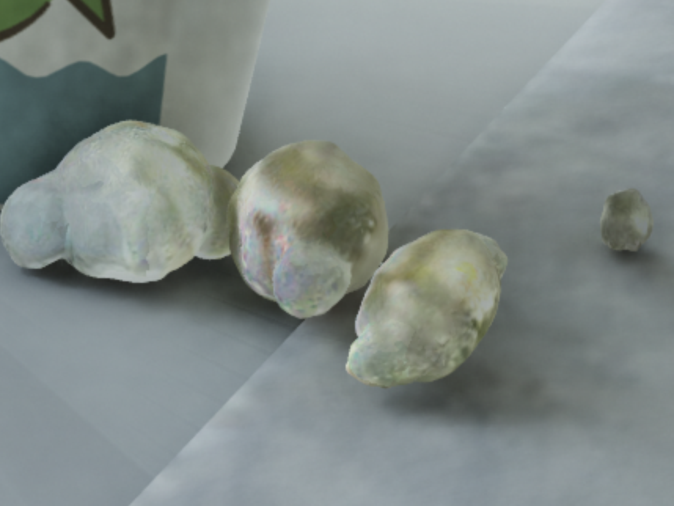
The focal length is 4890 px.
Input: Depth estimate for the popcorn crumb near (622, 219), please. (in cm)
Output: 62.2cm
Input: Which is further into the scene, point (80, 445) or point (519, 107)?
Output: point (519, 107)
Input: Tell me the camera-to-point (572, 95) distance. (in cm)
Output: 66.8cm
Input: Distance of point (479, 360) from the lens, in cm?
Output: 59.3cm
